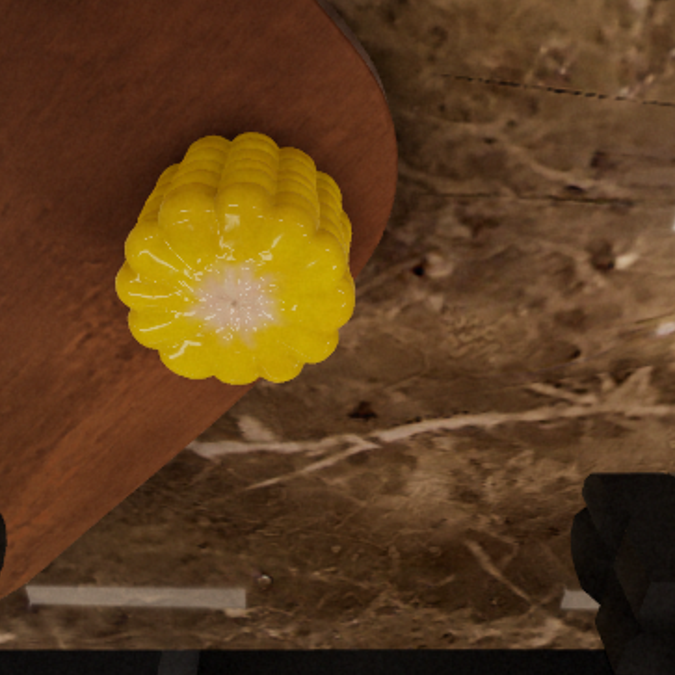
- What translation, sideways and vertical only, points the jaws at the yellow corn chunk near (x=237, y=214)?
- Left: 9 mm and up: 23 mm.
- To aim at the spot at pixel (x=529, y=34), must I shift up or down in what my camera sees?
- Up.
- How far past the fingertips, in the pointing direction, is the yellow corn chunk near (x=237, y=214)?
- ~41 mm.
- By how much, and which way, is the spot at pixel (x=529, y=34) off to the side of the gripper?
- Right: 52 mm.
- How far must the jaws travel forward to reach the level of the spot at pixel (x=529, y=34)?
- ~91 mm.
